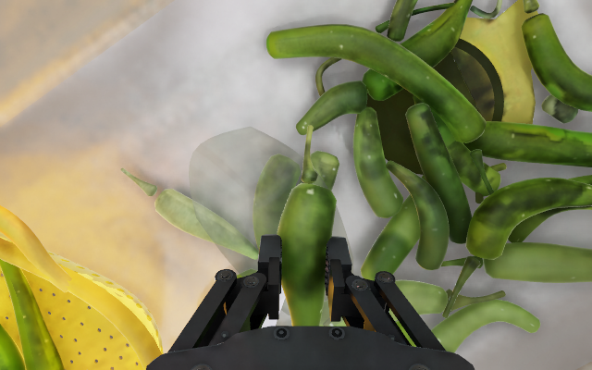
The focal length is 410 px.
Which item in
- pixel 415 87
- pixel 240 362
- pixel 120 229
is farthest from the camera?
pixel 120 229

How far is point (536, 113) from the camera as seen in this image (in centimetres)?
25.0

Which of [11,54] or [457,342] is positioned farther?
[457,342]

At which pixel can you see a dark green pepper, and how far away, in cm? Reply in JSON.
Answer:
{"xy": [440, 172], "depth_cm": 22.3}

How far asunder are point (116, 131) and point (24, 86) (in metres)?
0.06

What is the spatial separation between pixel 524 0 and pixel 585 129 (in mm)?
87

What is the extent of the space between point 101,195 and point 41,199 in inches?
1.54

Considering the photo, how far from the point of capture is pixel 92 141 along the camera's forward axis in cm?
25.6

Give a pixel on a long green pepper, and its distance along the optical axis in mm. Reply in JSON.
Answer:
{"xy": [345, 43], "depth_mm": 221}

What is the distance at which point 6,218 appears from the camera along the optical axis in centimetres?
18.1

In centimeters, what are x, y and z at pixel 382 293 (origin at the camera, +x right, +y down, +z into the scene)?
(3.0, 3.8, 14.3)

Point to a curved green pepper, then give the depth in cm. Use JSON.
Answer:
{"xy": [484, 311], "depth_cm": 24.3}

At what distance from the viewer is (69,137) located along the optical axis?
256mm

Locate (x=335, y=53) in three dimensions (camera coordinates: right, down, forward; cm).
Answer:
(2.2, -7.3, 22.6)

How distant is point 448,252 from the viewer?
0.26 metres

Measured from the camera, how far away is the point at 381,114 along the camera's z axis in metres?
0.25

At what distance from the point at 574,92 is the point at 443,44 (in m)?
0.08

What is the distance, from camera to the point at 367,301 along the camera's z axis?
138 millimetres

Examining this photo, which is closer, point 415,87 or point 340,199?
point 415,87

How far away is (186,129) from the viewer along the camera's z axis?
0.844 feet
